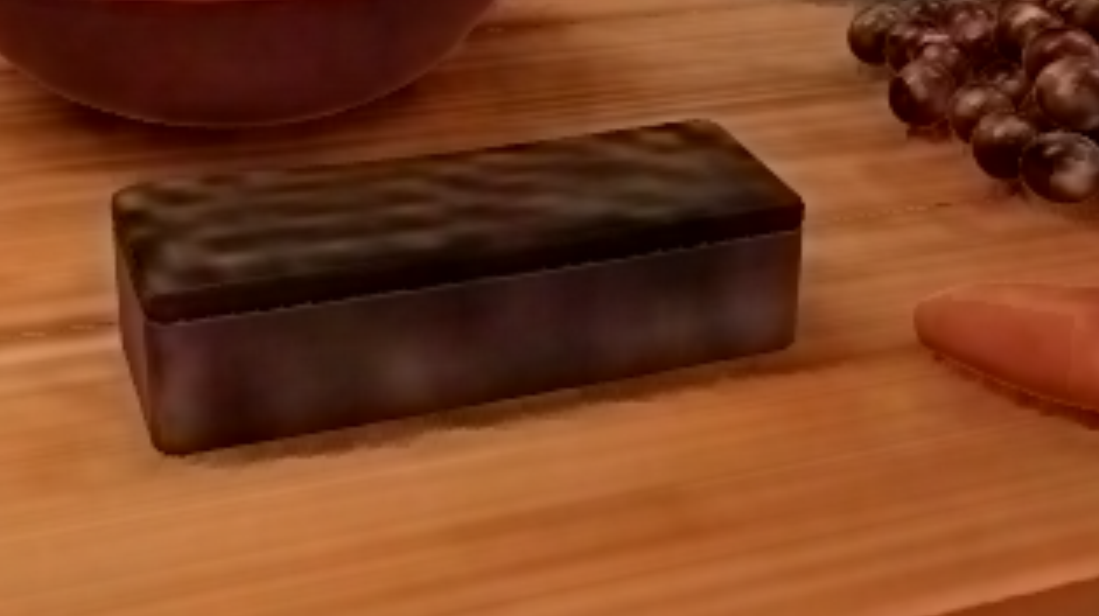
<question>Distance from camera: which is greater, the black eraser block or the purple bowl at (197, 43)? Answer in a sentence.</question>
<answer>The purple bowl is farther.</answer>
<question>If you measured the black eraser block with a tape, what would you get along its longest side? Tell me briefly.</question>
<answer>12.7cm end to end.</answer>
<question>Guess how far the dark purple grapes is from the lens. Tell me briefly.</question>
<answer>Close to 50.1cm.</answer>
